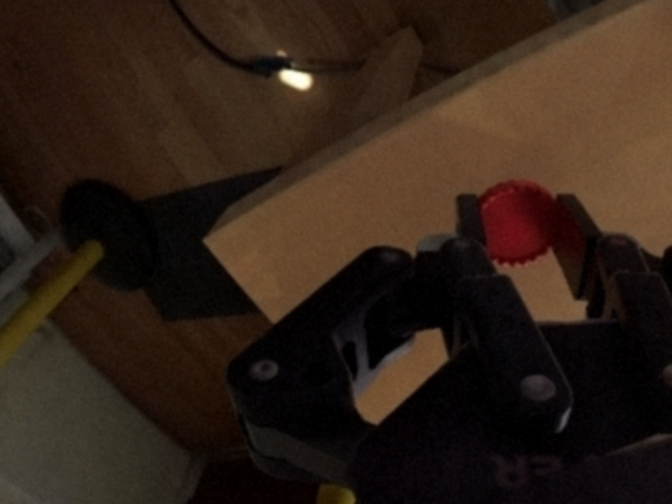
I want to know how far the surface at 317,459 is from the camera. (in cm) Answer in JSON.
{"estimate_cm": 8.2}
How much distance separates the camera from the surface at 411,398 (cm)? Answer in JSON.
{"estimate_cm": 8.1}
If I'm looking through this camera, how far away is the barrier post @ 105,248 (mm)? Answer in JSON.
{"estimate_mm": 1258}
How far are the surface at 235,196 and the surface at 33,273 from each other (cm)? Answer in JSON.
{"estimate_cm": 94.9}
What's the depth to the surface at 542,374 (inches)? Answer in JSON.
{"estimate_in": 2.8}
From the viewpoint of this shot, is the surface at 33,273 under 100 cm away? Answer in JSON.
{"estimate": false}
